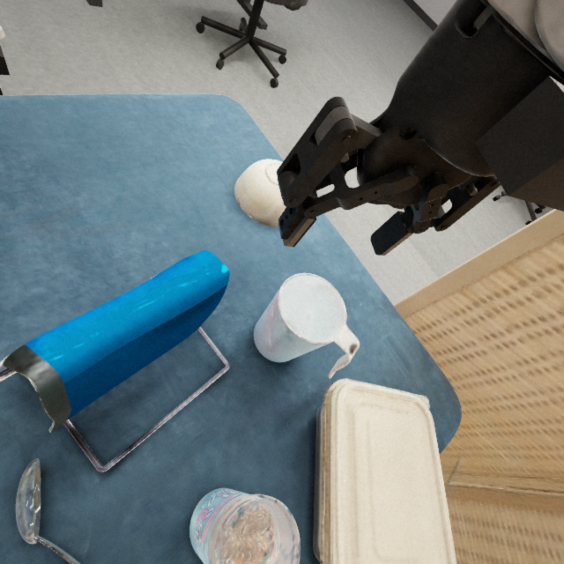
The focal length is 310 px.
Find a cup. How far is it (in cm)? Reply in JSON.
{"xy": [303, 310], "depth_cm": 39.7}
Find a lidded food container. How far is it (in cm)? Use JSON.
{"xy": [318, 527], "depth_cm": 30.7}
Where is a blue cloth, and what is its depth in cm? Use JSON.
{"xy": [85, 360], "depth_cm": 18.5}
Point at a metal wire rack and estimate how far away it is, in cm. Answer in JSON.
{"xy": [92, 456], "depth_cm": 26.7}
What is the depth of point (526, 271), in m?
0.448
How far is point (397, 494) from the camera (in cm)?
29.7
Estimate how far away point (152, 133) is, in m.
0.488
